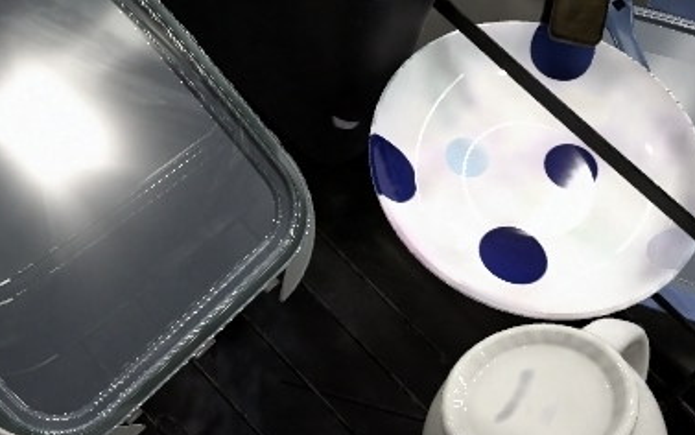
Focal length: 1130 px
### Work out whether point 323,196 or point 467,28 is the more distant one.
point 323,196

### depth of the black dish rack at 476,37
45.4 cm

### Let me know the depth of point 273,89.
49.1 cm

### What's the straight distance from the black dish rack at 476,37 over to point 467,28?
0.5 cm

